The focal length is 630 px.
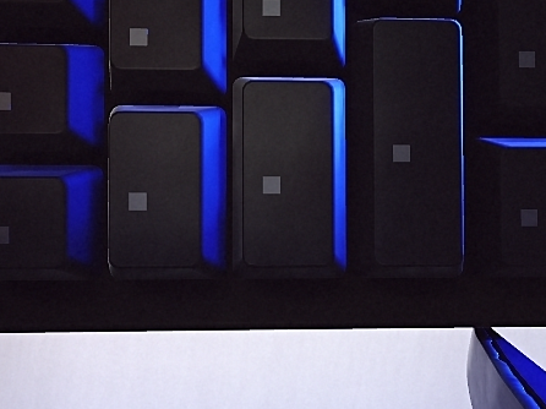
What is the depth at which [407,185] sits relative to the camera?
3.60 inches

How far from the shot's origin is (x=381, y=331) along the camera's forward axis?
0.22 meters

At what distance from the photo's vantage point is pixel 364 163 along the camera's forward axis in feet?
0.31

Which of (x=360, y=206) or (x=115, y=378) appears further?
(x=115, y=378)

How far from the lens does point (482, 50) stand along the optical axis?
0.10 meters

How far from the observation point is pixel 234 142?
0.10 m

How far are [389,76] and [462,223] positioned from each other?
24 millimetres

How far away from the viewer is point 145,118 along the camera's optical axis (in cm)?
8.9

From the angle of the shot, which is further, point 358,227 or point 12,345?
point 12,345

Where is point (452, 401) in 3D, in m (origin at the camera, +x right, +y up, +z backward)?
(0.062, -0.068, -0.217)

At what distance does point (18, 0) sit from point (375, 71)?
0.05 meters

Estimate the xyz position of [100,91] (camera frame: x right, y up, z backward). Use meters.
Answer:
(-0.027, 0.018, -0.097)

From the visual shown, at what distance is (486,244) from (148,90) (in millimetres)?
57

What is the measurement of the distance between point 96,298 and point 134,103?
0.03m

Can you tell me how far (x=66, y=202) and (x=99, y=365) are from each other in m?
0.15

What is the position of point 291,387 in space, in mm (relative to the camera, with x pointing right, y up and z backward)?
(7, -64, -221)

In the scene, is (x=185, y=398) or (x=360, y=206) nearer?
(x=360, y=206)

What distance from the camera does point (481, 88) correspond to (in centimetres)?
9.7

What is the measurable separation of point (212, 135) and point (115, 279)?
0.03 meters

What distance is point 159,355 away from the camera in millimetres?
225

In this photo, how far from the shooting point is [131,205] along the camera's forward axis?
89mm
